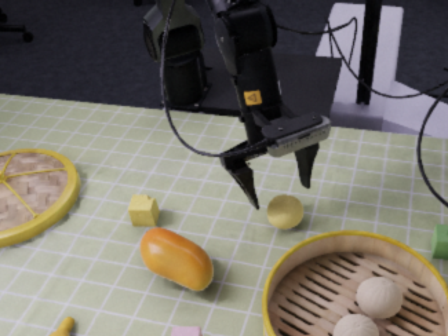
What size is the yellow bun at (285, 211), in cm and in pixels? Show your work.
Physical size ≈ 5.2 cm
Endpoints: (267, 211), (303, 211)
Size in the image = 303 - 267 = 36 px
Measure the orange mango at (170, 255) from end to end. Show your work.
Physical size ≈ 10.9 cm
Endpoints: (140, 241), (212, 276)
Size in the image = √((212 - 140)² + (276 - 241)²) = 80 px
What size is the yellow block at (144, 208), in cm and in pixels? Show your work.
Physical size ≈ 4.9 cm
Endpoints: (144, 194), (144, 227)
Size in the image = 227 - 194 = 33 px
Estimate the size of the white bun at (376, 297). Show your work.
Physical size ≈ 5.2 cm
Endpoints: (357, 297), (402, 297)
Size in the image = 402 - 357 = 45 px
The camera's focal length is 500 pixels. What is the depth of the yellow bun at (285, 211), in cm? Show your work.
Distance from the camera = focal length × physical size / size in the image = 500 × 5.2 / 36 = 72.2 cm
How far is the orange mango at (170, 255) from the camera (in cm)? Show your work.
Distance from the camera = focal length × physical size / size in the image = 500 × 10.9 / 80 = 68.1 cm
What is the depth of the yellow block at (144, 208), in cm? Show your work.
Distance from the camera = focal length × physical size / size in the image = 500 × 4.9 / 33 = 74.2 cm
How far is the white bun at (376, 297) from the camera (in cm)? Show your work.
Distance from the camera = focal length × physical size / size in the image = 500 × 5.2 / 45 = 57.8 cm
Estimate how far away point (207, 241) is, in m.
0.72
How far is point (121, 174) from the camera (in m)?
0.83
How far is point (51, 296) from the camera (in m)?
0.66
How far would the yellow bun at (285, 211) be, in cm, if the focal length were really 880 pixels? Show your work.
Distance from the camera = focal length × physical size / size in the image = 880 × 5.2 / 36 = 127.1 cm
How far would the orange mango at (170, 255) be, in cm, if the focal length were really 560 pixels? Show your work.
Distance from the camera = focal length × physical size / size in the image = 560 × 10.9 / 80 = 76.3 cm
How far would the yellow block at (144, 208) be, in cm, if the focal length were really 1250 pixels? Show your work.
Distance from the camera = focal length × physical size / size in the image = 1250 × 4.9 / 33 = 185.6 cm
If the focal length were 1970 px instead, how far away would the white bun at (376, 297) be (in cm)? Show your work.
Distance from the camera = focal length × physical size / size in the image = 1970 × 5.2 / 45 = 227.6 cm
